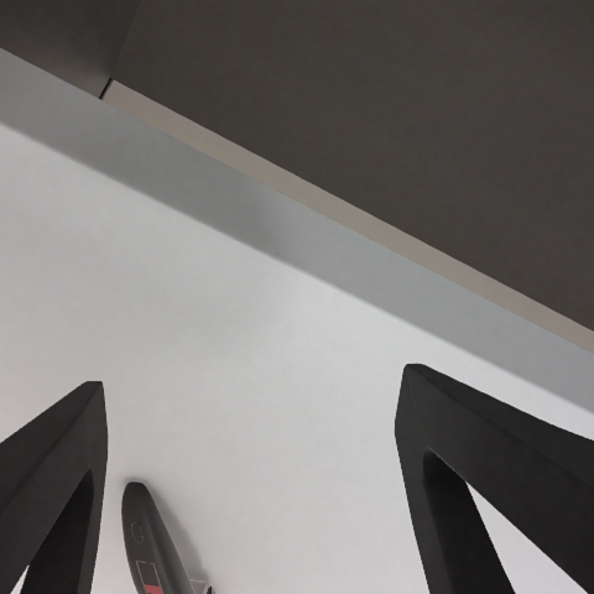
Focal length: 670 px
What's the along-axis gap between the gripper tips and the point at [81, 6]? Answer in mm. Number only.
354
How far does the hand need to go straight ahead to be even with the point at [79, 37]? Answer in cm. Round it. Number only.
41
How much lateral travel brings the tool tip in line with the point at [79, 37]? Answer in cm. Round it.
left by 10
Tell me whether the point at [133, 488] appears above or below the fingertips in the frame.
below
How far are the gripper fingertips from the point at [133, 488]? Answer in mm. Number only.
184
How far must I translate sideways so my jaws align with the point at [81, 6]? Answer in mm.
left by 85
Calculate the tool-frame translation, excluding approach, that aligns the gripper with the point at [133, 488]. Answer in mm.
left by 39 / down by 136
